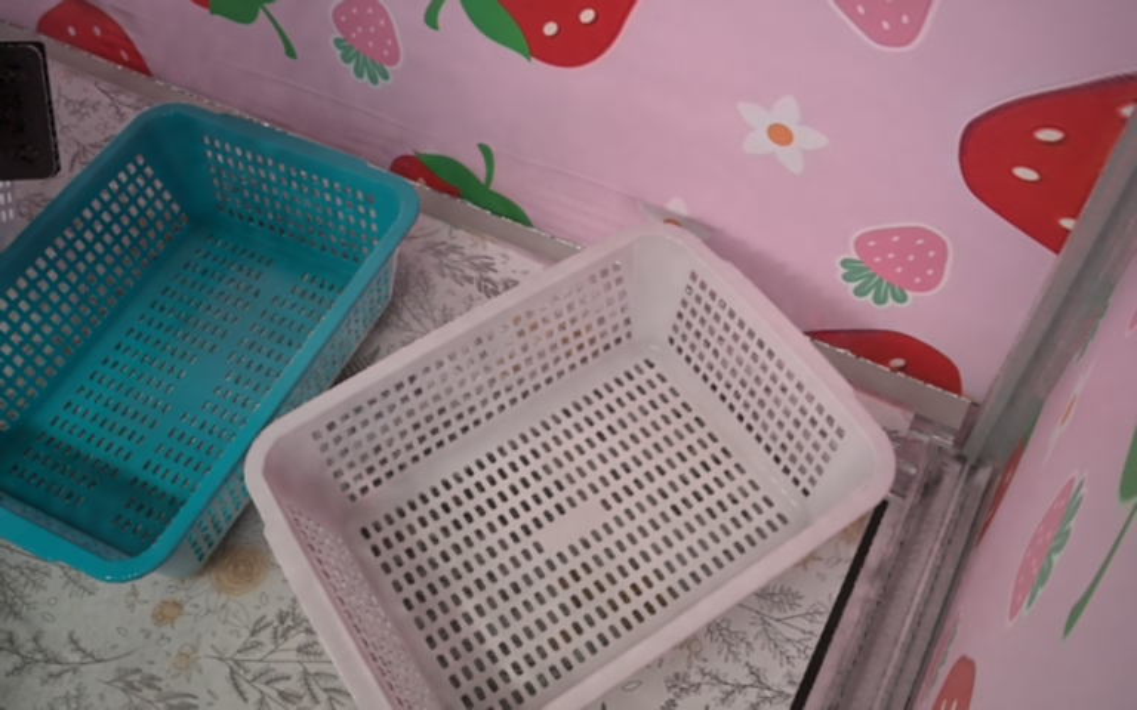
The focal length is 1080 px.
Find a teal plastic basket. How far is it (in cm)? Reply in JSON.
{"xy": [166, 132], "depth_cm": 87.4}
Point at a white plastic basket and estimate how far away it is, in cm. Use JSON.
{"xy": [277, 472], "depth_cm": 69.4}
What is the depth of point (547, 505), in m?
0.764
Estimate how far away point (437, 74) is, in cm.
84.9
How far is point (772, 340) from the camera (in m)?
0.720
